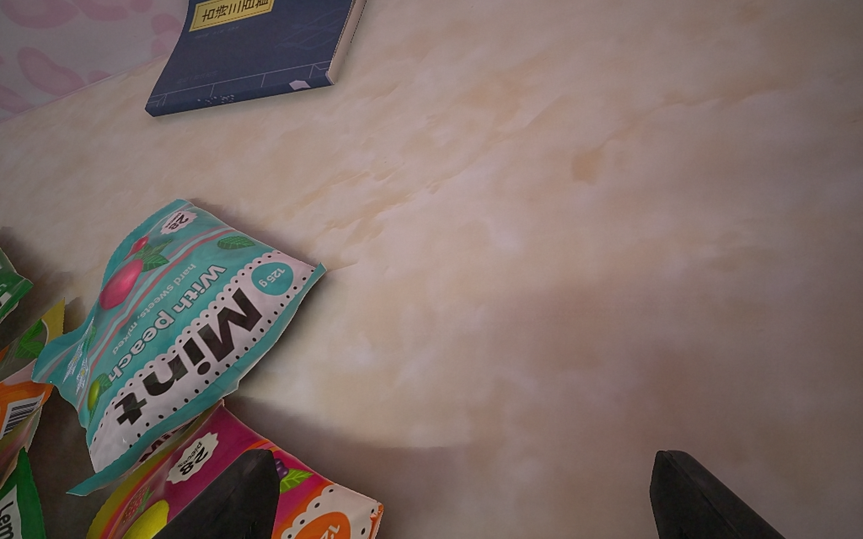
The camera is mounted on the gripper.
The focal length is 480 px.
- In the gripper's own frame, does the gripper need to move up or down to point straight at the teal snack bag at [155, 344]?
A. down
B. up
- A
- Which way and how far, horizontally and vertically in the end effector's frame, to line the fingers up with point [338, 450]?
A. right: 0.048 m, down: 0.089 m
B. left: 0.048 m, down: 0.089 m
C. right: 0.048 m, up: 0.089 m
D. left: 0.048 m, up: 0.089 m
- B
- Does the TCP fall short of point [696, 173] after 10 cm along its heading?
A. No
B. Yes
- B
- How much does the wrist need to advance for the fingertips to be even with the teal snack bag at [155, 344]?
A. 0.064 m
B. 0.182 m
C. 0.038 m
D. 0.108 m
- D
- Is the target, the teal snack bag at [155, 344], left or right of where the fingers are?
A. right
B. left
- B
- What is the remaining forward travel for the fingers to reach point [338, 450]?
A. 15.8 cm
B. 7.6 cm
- B
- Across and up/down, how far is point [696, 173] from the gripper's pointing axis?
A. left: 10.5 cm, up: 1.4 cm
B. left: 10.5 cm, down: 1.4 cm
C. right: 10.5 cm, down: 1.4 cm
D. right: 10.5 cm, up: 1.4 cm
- D
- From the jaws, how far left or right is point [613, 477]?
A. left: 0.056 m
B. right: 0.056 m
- B
